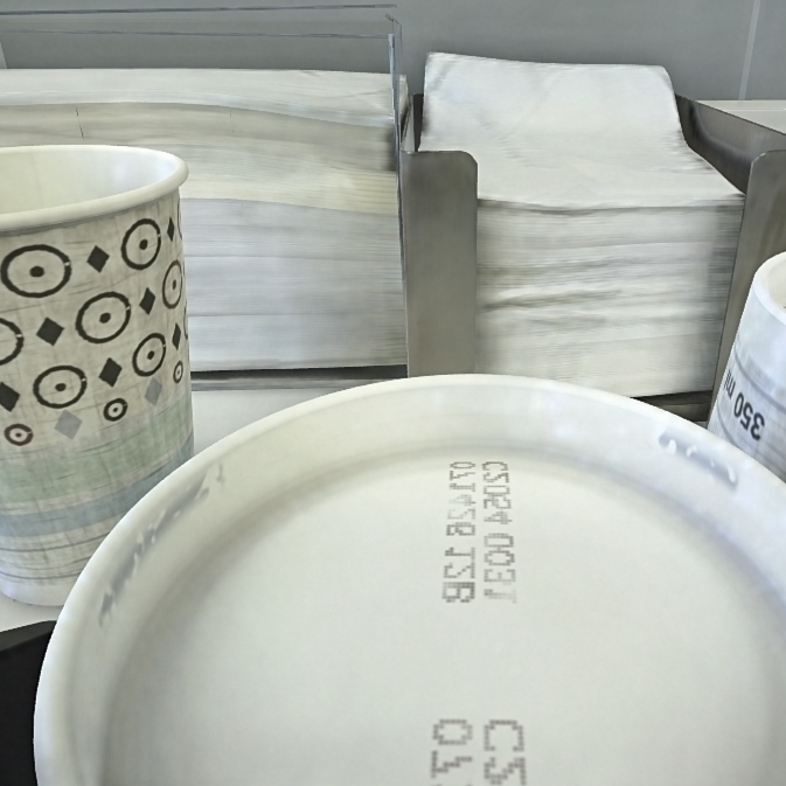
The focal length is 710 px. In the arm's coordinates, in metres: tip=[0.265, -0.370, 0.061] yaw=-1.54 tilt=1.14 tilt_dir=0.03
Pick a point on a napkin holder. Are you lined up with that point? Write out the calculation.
Napkin holder: pixel (450, 350)
Spot straight below the gripper: below the picture
Offset right in the picture ≈ -0.009 m
Offset up in the picture ≈ 0.177 m
Picture right, in the arm's axes = (cos(yaw), sin(yaw)) = (cos(-1.54), sin(-1.54)) = (0.031, -1.000)
Picture up, in the arm's axes = (-sin(yaw), cos(yaw)) = (1.000, 0.031)
Move = offset right × picture right + offset up × picture up = -0.009 × (0.031, -1.000) + 0.177 × (1.000, 0.031) = (0.177, 0.014) m
Goal = tip + move = (0.265, -0.370) + (0.177, 0.014) = (0.442, -0.356) m
Distance to move = √(0.177² + 0.014²) = 0.178 m
Lined up (within 0.02 m)? 0.178 ≥ 0.02, so no
